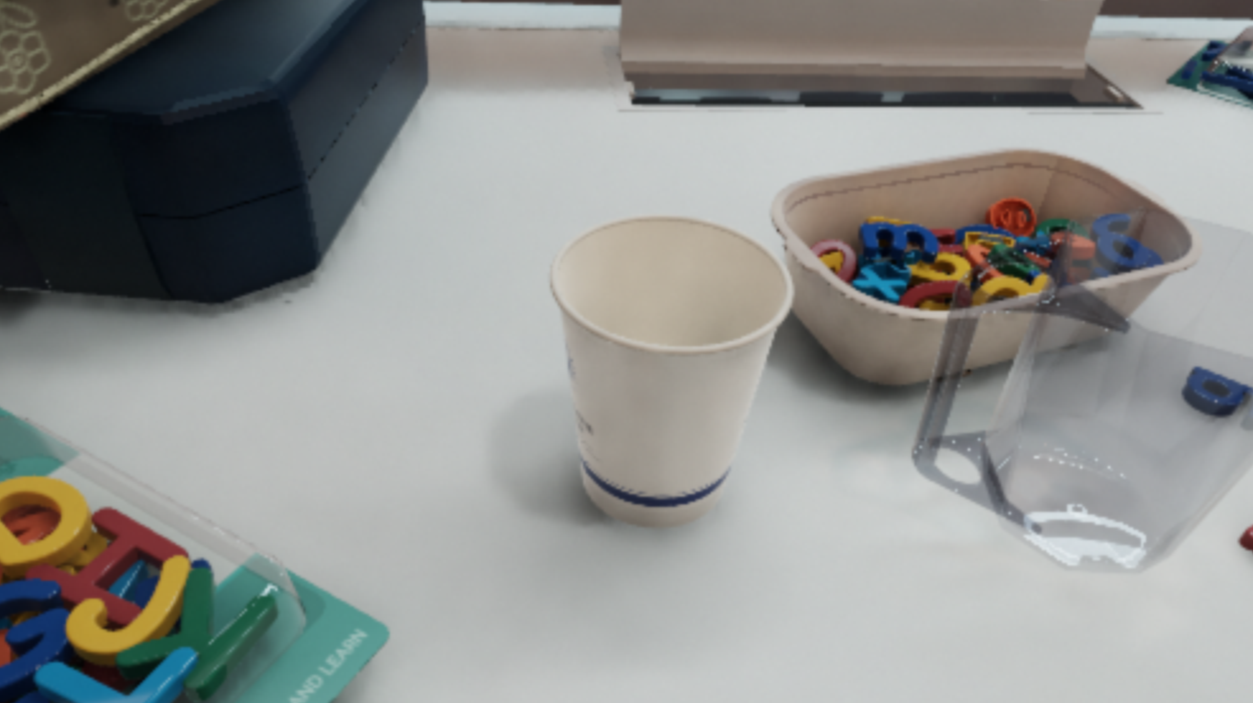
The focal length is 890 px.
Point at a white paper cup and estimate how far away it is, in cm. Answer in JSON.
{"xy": [665, 388], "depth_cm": 25.6}
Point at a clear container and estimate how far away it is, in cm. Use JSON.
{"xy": [1126, 342], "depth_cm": 24.4}
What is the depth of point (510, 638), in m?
0.271
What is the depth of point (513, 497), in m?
0.314
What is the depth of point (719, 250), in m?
0.298
